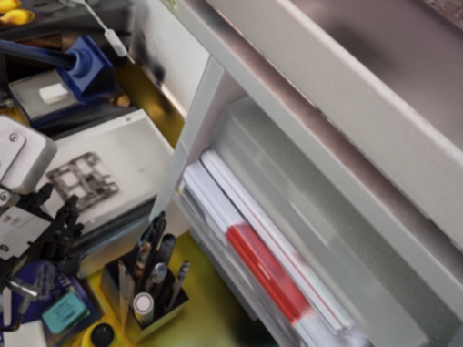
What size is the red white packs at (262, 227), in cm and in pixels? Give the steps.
True size ~ 16.2 cm
Edge pixels: (201, 152), (346, 330)
Size in the image = sqrt((346 - 201)**2 + (330 - 152)**2) = 230 px
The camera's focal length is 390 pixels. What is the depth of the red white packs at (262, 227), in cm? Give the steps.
Depth = focal length * true size / size in the image = 390 * 16.2 / 230 = 27.5 cm
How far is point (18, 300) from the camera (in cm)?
43.1
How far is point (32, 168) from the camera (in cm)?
25.5
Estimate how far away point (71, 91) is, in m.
0.550
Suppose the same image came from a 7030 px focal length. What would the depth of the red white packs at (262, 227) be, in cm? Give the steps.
Depth = focal length * true size / size in the image = 7030 * 16.2 / 230 = 495.2 cm
